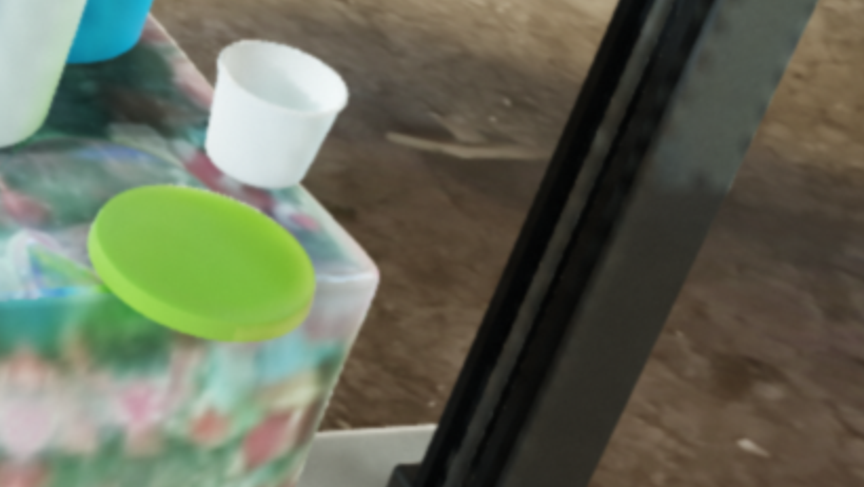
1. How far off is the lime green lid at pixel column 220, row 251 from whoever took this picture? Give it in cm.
It's 135 centimeters away.
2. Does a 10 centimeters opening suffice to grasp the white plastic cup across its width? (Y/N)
Y
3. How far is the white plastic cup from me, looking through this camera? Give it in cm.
I'd estimate 149 centimeters.
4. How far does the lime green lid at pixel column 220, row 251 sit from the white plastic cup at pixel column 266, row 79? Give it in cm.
Roughly 17 centimeters in a straight line.
